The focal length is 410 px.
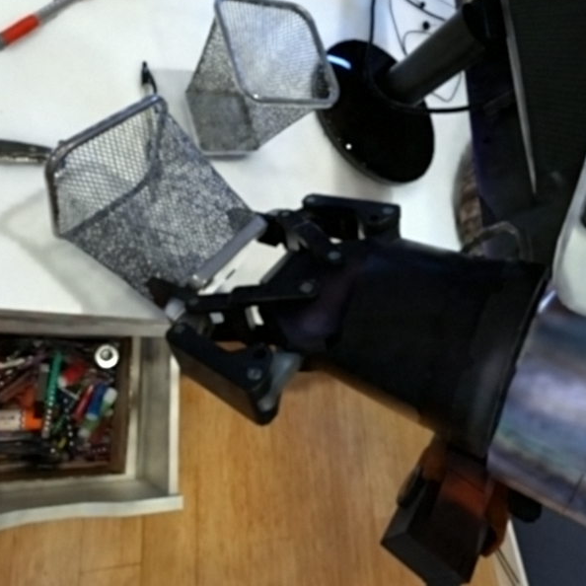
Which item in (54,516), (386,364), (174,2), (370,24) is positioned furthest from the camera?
(370,24)

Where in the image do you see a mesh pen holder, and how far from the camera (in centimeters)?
[230, 113], 40.8 centimeters

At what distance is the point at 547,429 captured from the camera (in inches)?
5.54

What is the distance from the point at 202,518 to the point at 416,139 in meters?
0.964

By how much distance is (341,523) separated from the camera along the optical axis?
1.283 metres

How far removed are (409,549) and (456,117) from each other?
24.02 inches

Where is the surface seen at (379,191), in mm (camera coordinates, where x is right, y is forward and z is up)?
(86, 520, 128)

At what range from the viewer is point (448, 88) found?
66.4cm

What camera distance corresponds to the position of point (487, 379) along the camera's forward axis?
0.152m

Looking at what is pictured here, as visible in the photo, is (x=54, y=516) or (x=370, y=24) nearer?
(x=54, y=516)

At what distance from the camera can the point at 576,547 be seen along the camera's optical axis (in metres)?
1.433

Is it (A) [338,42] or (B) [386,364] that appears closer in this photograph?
(B) [386,364]

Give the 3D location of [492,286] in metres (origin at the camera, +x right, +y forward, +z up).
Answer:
(0.061, 0.159, 0.005)

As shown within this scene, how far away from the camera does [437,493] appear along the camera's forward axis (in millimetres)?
209

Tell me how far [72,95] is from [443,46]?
0.364 metres

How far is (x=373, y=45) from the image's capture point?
55.3 cm

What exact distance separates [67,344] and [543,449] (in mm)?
592

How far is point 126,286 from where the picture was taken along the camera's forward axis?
312 millimetres
